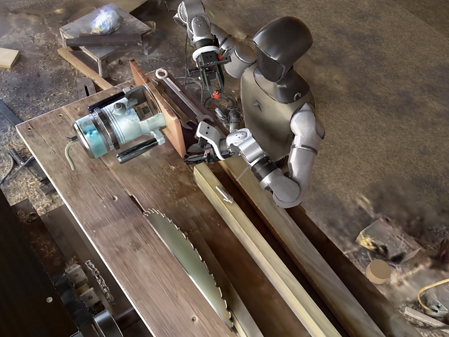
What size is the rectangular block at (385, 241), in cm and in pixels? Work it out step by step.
Physical size ≈ 23.3 cm
Edge pixels: (368, 226), (406, 260)
Size in the image = √((406 − 368)² + (260 − 226)²) = 51 px
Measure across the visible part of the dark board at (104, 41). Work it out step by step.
Physical size ≈ 41.6 cm
Edge pixels: (65, 42), (141, 41)
Size in the image = √((141 − 65)² + (42 − 41)²) = 76 px
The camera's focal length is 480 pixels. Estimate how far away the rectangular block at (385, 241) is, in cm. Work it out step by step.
Distance = focal length × physical size / size in the image = 480 × 23.3 / 51 = 219.3 cm
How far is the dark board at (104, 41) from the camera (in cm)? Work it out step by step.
Distance = focal length × physical size / size in the image = 480 × 41.6 / 76 = 262.7 cm
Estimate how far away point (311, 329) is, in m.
1.075
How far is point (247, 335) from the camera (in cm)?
103.5
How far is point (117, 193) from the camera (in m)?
1.272
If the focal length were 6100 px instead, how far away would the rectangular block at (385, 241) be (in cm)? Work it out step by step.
Distance = focal length × physical size / size in the image = 6100 × 23.3 / 51 = 2786.9 cm
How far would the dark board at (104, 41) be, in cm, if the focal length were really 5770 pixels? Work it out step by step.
Distance = focal length × physical size / size in the image = 5770 × 41.6 / 76 = 3158.3 cm
